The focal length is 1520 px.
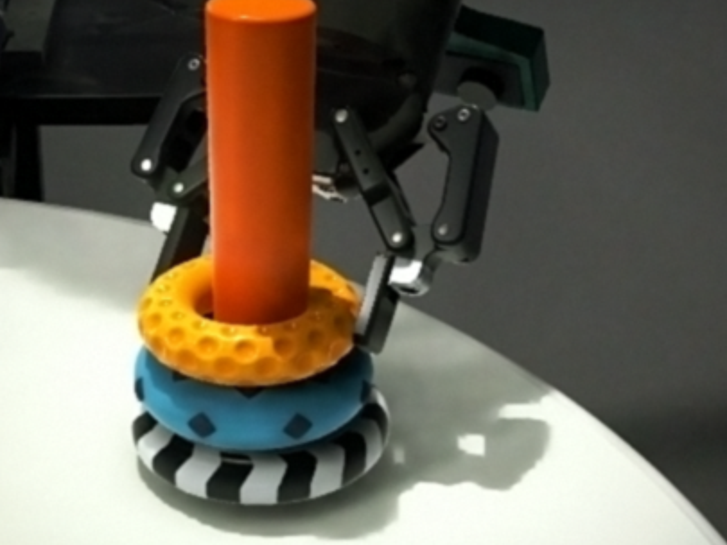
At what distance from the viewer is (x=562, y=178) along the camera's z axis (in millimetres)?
2063

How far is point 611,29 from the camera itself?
1935 mm

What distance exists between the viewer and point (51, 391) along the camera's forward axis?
0.673 meters

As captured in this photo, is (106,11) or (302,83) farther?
(106,11)

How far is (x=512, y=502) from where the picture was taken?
23.86 inches

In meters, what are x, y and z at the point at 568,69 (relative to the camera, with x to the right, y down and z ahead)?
(0.270, -0.269, 2.000)

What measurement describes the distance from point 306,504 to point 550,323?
1.585 metres

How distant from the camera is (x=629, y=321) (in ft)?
6.762

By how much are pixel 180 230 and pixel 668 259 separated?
1.436 metres

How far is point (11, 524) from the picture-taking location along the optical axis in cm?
58.4

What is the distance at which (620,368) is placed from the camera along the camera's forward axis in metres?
2.097

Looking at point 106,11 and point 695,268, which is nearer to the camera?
point 106,11

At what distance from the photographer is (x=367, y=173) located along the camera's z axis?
60.3 cm

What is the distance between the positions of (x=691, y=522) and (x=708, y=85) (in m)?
1.341

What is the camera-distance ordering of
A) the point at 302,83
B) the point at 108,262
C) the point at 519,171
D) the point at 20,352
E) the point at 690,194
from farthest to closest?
the point at 519,171, the point at 690,194, the point at 108,262, the point at 20,352, the point at 302,83

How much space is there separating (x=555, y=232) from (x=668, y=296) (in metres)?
0.190

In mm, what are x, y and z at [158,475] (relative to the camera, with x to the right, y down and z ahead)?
(-81, 81, 600)
